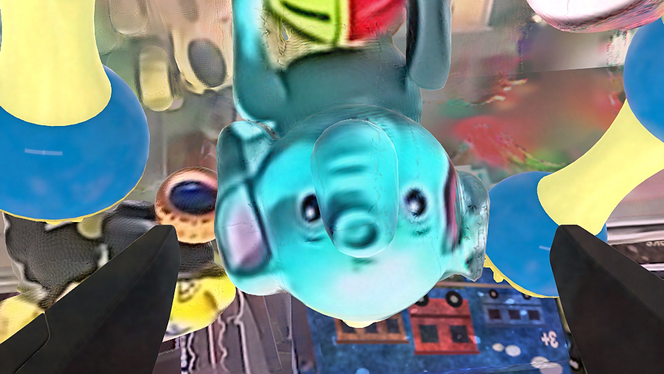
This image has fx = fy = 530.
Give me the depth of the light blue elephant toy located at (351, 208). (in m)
Maybe 0.091 m.
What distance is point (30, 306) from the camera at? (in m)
Roughly 0.239 m from the viewpoint.
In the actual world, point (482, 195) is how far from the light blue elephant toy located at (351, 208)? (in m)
Looks like 0.056 m.
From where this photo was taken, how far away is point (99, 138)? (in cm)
17.3 cm or so.
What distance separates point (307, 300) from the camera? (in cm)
Point (307, 300) sits about 12.6 cm away.
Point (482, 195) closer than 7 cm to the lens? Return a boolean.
False
